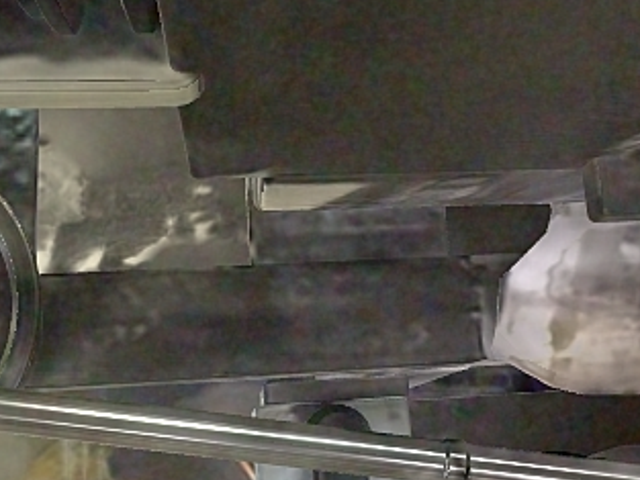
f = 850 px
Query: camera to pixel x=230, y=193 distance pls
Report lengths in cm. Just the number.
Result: 112.6
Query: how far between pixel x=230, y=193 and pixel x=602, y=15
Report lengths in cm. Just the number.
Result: 95.5
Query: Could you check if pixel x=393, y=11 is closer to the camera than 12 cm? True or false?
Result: False.
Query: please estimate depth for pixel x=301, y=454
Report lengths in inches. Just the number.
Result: 9.3
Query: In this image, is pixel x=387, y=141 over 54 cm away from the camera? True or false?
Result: False.
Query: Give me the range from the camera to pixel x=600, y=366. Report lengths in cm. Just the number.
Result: 40.3
